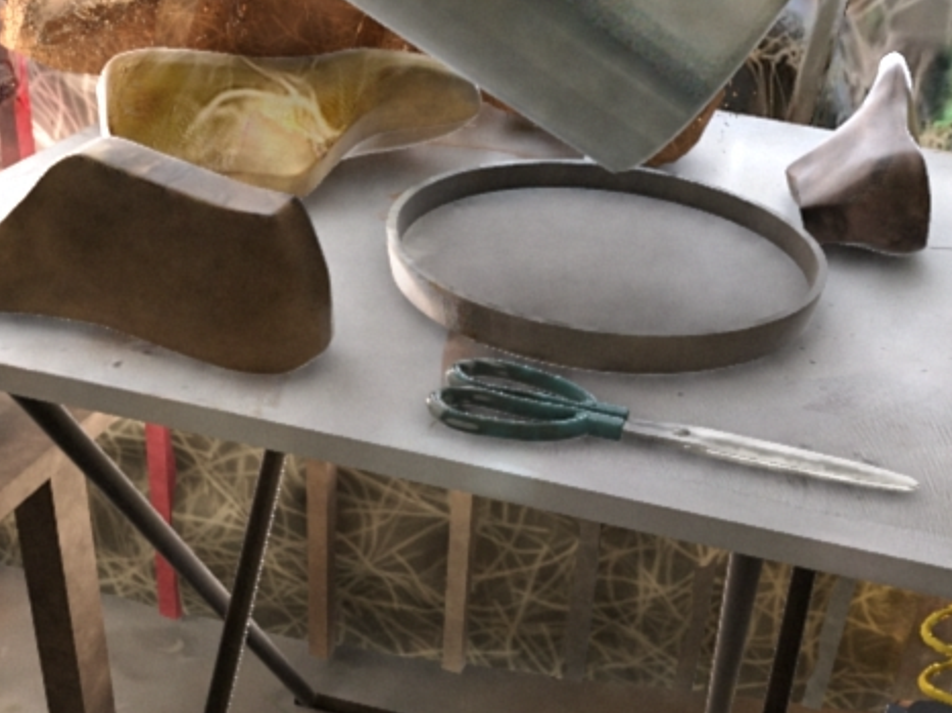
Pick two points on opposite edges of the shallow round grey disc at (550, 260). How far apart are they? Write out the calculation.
Real size ≈ 24.1 cm
Opposite edges: (388, 240), (820, 295)
Size in pixels = √((820 - 388)² + (295 - 240)²) = 435 px
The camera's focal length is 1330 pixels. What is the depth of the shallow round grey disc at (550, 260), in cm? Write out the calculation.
Distance = focal length · real size / size in pixels = 1330 · 24.1 / 435 = 73.7 cm
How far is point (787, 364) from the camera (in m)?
0.68
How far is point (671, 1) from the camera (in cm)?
54.8
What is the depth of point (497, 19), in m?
0.56
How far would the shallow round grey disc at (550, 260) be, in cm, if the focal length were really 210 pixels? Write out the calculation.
Distance = focal length · real size / size in pixels = 210 · 24.1 / 435 = 11.6 cm
